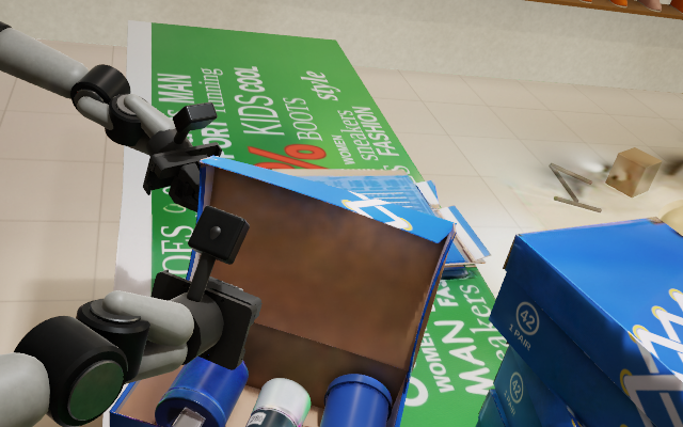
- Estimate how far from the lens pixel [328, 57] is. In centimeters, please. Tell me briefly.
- Roughly 217 cm.
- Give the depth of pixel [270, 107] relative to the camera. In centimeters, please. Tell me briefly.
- 177 cm or so.
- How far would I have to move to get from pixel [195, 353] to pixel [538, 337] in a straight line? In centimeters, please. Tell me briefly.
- 36 cm
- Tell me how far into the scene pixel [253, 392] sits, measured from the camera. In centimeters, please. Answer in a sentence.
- Its depth is about 96 cm.
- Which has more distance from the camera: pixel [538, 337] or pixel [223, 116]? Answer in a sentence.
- Pixel [223, 116] is the farther one.
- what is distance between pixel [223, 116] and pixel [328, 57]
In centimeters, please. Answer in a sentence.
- I get 60 cm.
